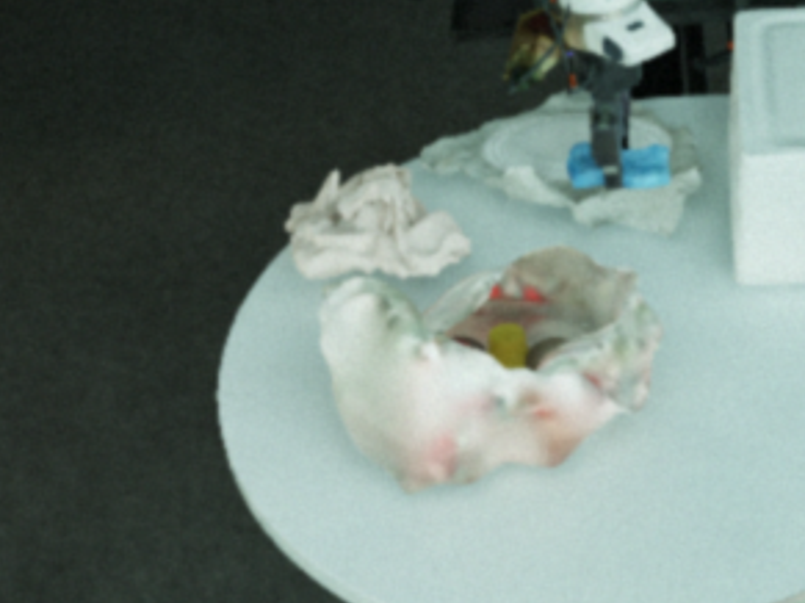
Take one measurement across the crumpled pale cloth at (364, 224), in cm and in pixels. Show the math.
Physical size ≈ 17.9 cm
Edges: (292, 232), (450, 215)
Size in the image = √((450 − 292)² + (232 − 215)²) = 159 px
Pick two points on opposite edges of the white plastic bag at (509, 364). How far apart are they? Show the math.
Physical size ≈ 32.7 cm
Edges: (334, 393), (660, 341)
Size in the image = √((660 − 334)² + (393 − 341)²) = 330 px
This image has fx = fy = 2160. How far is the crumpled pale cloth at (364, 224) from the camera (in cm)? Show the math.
Distance from the camera = focal length × physical size / size in the image = 2160 × 17.9 / 159 = 243.2 cm
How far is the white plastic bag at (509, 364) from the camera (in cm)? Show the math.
Distance from the camera = focal length × physical size / size in the image = 2160 × 32.7 / 330 = 214.0 cm
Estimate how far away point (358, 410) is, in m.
2.113
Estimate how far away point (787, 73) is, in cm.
247.9
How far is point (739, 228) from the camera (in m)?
2.357
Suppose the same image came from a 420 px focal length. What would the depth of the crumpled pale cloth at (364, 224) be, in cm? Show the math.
Distance from the camera = focal length × physical size / size in the image = 420 × 17.9 / 159 = 47.3 cm
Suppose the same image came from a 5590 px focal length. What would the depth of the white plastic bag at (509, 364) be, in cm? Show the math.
Distance from the camera = focal length × physical size / size in the image = 5590 × 32.7 / 330 = 553.9 cm
